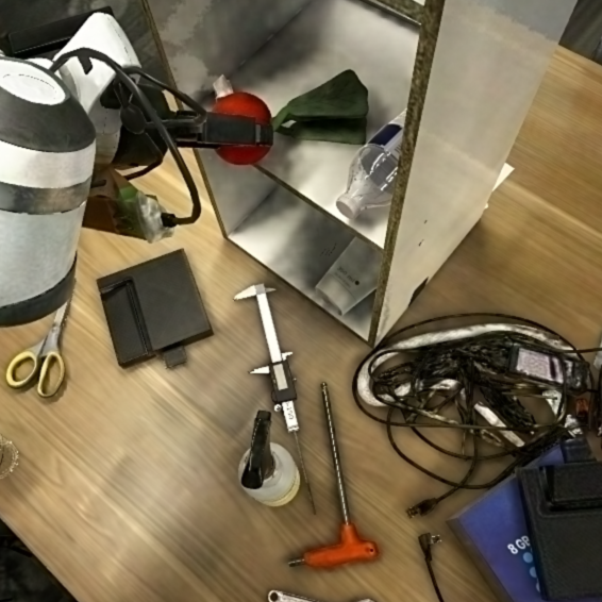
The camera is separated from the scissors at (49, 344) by 91.2 centimetres.
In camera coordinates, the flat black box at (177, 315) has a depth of 90.5 centimetres.
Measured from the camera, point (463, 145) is 56.1 centimetres away.
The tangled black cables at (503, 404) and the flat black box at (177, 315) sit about 49.4 centimetres from each other.
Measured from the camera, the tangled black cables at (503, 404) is 83.1 centimetres away.
